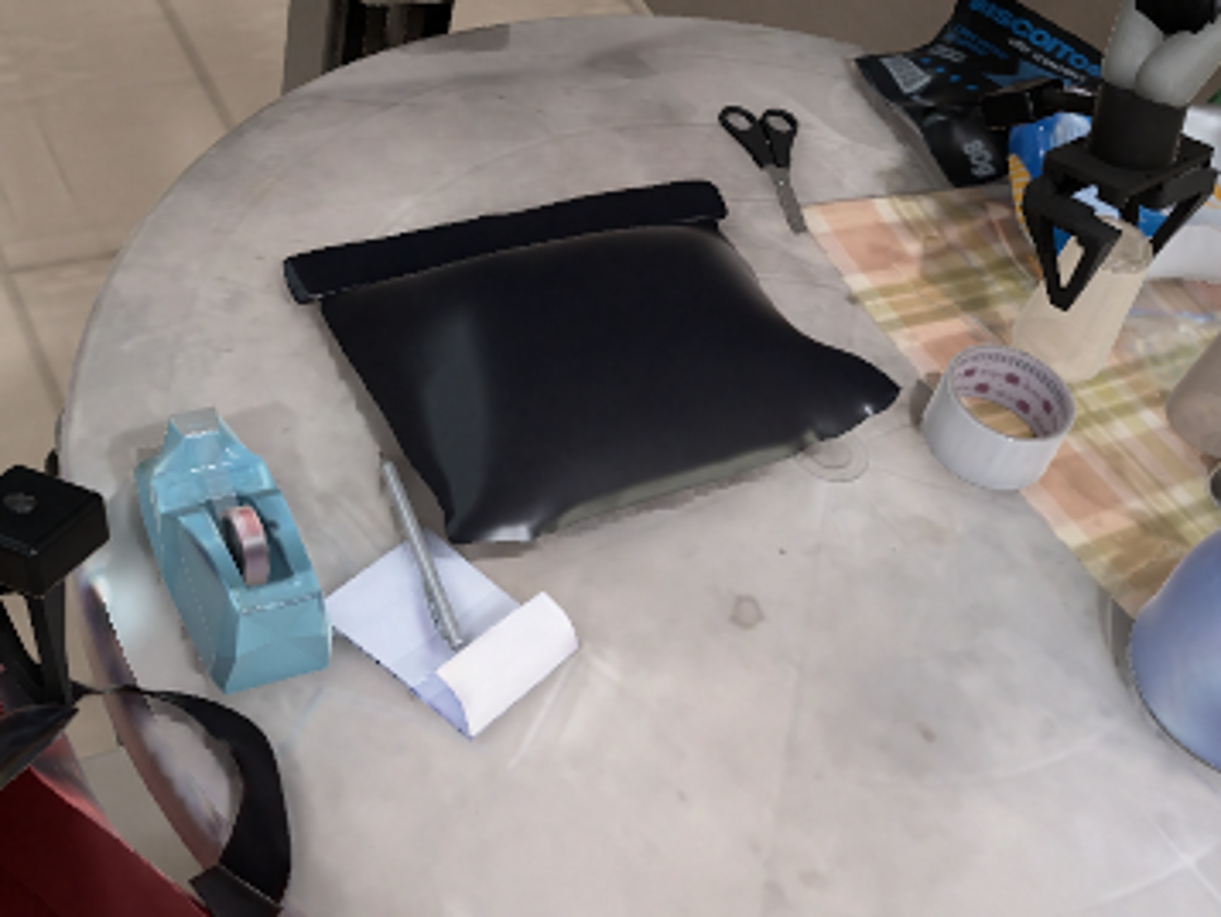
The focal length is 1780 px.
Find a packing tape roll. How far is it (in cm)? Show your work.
Pixel: (983, 364)
Edges: (937, 387), (1058, 448)
Span in pixels = √((1058 − 937)² + (448 − 387)²) = 136 px
Actual span ≈ 8.5 cm
Depth = focal length × actual span ÷ span in pixels = 1780 × 8.5 ÷ 136 = 111.2 cm
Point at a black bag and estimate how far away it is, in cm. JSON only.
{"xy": [586, 360], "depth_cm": 105.6}
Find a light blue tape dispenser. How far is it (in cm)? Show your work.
Pixel: (275, 641)
Edges: (172, 414), (282, 680)
Span in pixels = √((282 − 172)² + (680 − 414)²) = 288 px
Actual span ≈ 16.0 cm
Depth = focal length × actual span ÷ span in pixels = 1780 × 16.0 ÷ 288 = 98.9 cm
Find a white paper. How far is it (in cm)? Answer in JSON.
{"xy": [497, 665], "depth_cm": 94.5}
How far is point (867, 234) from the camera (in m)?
1.294
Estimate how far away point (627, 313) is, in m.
1.086
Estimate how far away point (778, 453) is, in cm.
108.3
